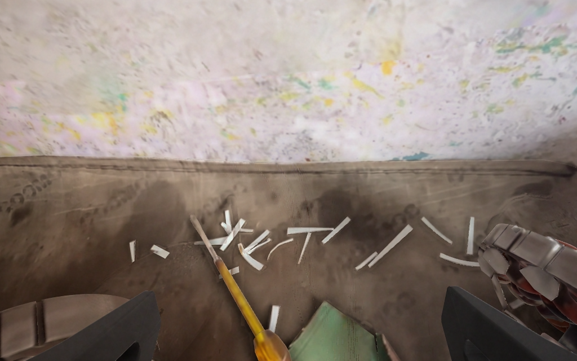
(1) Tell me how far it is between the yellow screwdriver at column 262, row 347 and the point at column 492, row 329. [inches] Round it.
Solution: The distance of the yellow screwdriver at column 262, row 347 from the point at column 492, row 329 is about 6 inches.
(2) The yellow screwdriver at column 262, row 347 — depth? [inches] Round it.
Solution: The depth of the yellow screwdriver at column 262, row 347 is 8 inches.
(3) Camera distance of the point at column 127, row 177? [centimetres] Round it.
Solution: From where the picture was taken, the point at column 127, row 177 is about 29 centimetres away.
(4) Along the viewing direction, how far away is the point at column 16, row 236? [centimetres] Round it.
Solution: Measured from the camera, the point at column 16, row 236 is 28 centimetres away.
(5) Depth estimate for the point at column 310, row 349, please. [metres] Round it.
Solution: The range from the camera to the point at column 310, row 349 is 0.21 metres.
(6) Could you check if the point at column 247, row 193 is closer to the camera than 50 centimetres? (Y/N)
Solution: Y
